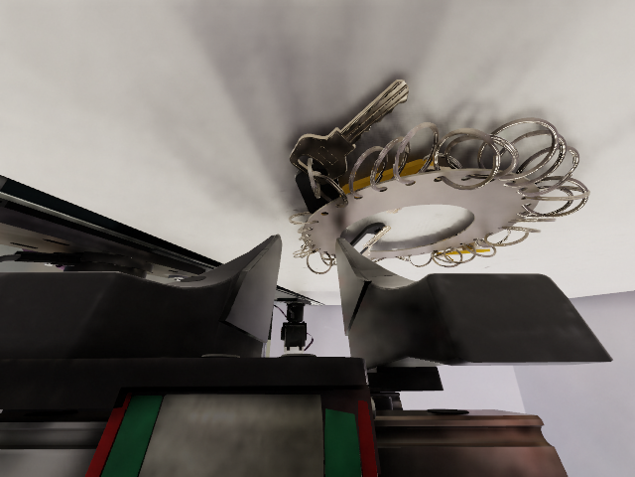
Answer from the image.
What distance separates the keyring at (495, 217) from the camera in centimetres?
12.5 centimeters

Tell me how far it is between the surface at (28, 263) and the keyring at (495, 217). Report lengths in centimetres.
56.4 centimeters

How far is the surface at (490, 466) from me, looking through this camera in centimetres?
2.5 centimeters

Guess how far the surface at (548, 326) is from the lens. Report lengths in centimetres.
3.0 centimeters

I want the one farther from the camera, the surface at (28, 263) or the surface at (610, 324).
The surface at (610, 324)

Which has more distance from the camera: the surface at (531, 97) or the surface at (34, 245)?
The surface at (34, 245)

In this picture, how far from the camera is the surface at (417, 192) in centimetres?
9.7 centimeters

